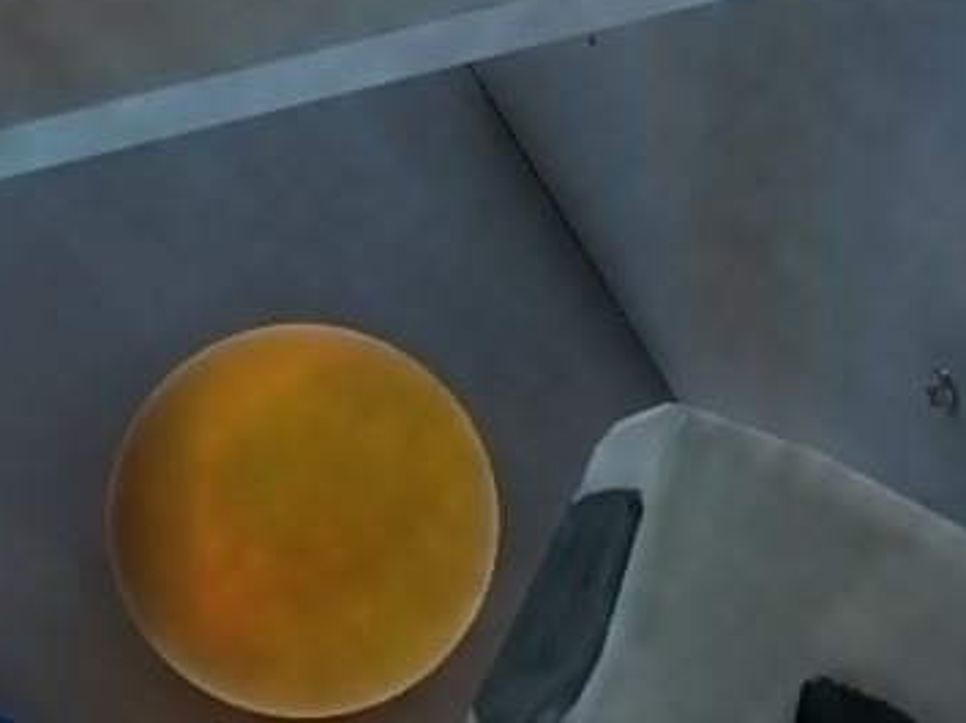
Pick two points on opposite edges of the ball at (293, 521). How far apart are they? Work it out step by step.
True span ~ 6.3 cm
Opposite edges: (106, 521), (498, 521)
Span in pixels = 498 - 106 = 392 px
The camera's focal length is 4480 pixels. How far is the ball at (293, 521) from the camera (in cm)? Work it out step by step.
Depth = focal length * true span / span in pixels = 4480 * 6.3 / 392 = 72.0 cm
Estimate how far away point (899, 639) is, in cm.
48.3
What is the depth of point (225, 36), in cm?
51.0
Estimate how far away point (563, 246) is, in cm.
81.6
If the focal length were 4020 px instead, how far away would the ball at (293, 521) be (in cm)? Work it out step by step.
Depth = focal length * true span / span in pixels = 4020 * 6.3 / 392 = 64.6 cm
